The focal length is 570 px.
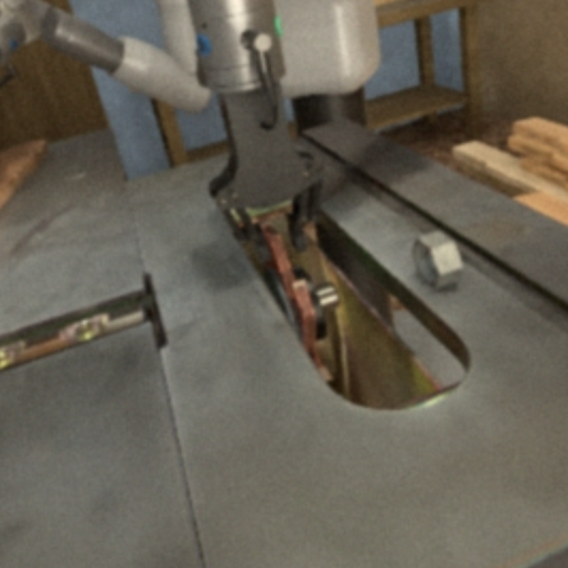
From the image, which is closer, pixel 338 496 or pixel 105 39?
pixel 338 496

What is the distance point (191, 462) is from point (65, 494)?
6.9 cm

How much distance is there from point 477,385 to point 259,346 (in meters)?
0.141

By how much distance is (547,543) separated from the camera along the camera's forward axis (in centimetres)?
24.6

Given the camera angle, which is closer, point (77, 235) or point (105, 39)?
point (77, 235)

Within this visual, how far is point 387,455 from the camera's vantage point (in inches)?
11.69

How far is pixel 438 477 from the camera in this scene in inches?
11.07

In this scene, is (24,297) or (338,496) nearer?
(338,496)

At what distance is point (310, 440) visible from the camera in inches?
12.37

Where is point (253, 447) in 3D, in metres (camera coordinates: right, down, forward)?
(-0.018, 0.085, 0.318)

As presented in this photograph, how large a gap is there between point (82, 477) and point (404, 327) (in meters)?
1.211

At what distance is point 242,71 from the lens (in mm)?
360

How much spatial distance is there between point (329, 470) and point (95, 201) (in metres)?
0.522

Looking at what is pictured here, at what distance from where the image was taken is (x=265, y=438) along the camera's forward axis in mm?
321

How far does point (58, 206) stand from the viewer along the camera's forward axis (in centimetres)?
71.4

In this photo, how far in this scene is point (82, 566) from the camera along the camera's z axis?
0.910 ft

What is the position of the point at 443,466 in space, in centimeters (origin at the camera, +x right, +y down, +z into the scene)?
(7.5, 8.5, 28.6)

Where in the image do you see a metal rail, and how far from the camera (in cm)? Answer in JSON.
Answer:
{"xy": [129, 314], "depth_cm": 46.2}
